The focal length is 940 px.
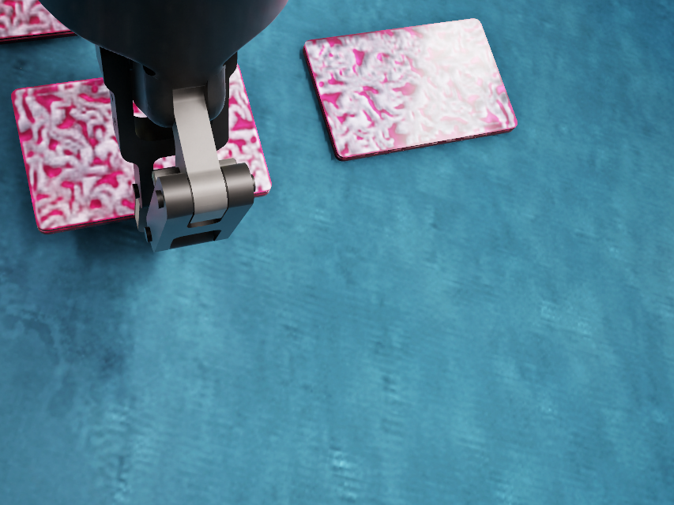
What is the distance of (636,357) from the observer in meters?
0.409

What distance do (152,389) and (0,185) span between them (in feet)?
0.330

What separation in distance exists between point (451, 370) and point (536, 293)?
0.179 ft

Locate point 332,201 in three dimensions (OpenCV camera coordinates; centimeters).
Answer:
(-0.2, -2.2, 40.0)

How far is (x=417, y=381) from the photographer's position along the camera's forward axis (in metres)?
0.382

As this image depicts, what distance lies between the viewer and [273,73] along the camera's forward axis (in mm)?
414

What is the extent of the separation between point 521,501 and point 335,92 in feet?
0.621

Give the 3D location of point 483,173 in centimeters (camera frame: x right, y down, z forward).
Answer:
(6.6, -3.6, 42.2)

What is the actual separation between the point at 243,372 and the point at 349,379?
4.3 cm

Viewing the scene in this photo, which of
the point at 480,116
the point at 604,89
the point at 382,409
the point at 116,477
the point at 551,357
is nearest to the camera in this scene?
the point at 116,477

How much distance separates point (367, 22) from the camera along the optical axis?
1.426ft

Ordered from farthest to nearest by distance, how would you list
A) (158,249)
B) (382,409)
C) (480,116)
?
(480,116) → (382,409) → (158,249)

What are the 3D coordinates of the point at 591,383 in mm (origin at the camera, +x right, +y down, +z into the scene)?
(109, 56, 399)

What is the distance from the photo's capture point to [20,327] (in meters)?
0.353

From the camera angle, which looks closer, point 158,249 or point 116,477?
point 158,249

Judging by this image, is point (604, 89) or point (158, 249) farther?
point (604, 89)

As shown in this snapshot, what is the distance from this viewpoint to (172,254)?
0.376 metres

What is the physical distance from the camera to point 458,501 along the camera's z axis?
0.369m

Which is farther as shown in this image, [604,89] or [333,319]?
[604,89]

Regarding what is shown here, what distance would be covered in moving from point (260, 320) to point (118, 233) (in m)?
0.066

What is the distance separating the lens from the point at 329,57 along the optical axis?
41.7 cm

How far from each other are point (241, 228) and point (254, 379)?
0.063 meters

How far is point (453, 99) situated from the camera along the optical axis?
1.395ft
